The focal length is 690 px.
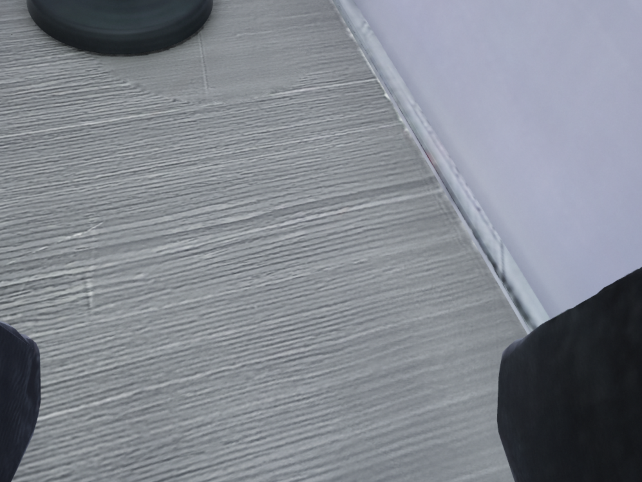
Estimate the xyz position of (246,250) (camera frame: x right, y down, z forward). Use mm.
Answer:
(-35, 5, 320)

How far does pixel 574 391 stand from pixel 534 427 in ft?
0.038

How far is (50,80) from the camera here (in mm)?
370

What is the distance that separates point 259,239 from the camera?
1.065 feet

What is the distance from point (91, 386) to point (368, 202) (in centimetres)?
15.9

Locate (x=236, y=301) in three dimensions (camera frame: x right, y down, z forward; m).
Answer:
(-0.037, 0.026, 0.303)

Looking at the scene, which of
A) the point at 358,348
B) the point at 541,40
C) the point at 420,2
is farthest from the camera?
the point at 420,2

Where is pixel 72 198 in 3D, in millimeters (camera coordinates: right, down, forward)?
(-119, -20, 324)

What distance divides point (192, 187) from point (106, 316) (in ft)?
0.266

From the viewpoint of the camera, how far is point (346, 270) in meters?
0.321

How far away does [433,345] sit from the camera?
30.3 centimetres

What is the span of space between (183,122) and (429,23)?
181 millimetres

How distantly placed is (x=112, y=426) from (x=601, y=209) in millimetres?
242

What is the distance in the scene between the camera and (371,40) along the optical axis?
1.656 ft

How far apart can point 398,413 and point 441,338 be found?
0.042 meters

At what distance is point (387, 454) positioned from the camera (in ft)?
0.887

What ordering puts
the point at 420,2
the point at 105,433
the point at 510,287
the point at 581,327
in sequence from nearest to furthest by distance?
1. the point at 581,327
2. the point at 105,433
3. the point at 510,287
4. the point at 420,2

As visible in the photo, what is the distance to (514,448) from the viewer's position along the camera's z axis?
3.16 inches

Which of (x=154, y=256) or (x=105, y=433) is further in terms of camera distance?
(x=154, y=256)

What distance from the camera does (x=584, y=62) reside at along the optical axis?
0.325 metres

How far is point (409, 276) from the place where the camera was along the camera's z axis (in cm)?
32.4

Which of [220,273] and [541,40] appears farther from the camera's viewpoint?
[541,40]

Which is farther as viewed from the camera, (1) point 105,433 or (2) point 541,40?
(2) point 541,40
